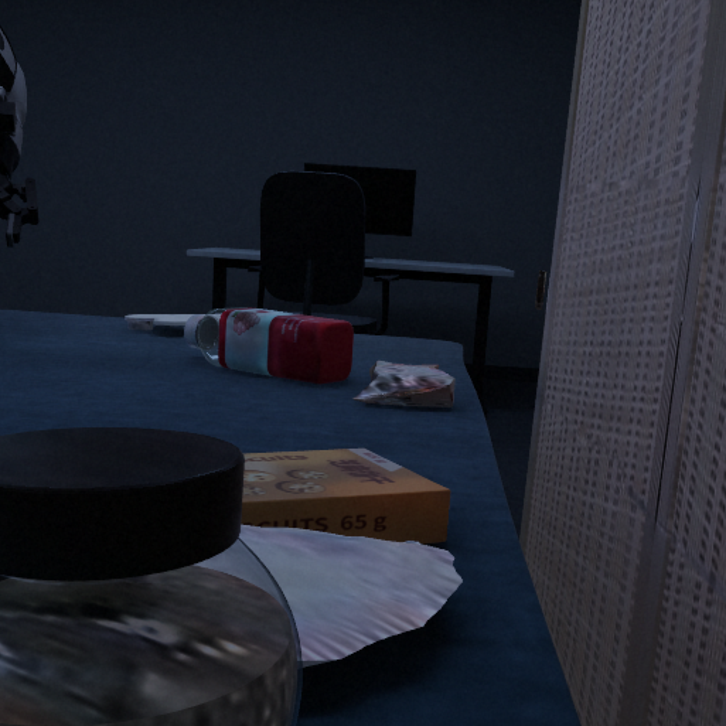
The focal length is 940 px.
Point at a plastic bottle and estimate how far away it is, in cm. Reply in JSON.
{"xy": [238, 346], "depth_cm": 94.2}
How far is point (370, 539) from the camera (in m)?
0.382
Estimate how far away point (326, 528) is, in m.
0.436
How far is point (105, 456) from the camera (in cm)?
21.0
